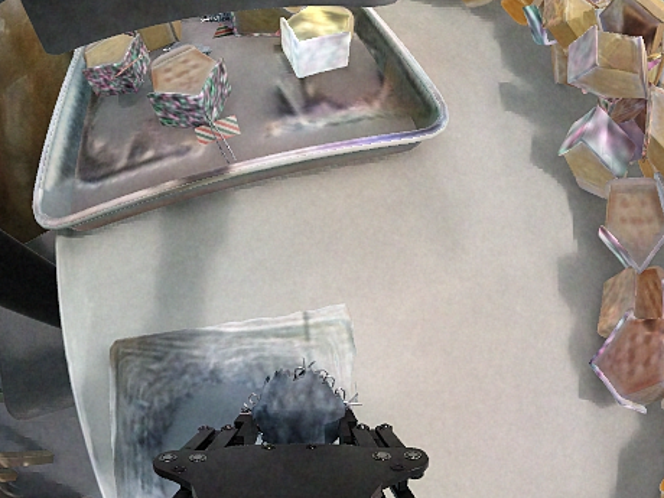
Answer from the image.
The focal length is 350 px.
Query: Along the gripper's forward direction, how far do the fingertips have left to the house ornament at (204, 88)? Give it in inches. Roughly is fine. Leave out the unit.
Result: 2
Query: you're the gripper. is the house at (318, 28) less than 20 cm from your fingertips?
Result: No
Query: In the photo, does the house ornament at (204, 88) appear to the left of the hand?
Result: Yes
